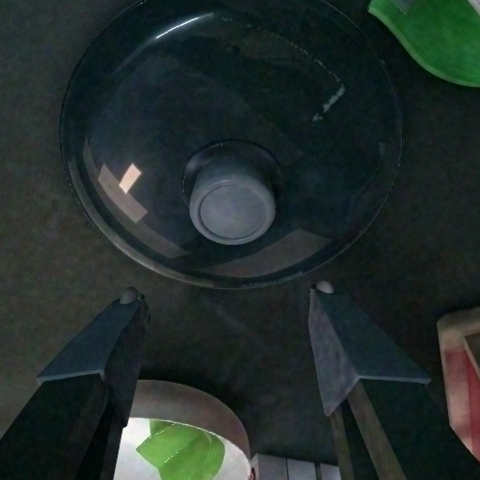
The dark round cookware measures 106 millimetres across.
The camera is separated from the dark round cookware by 131 millimetres.
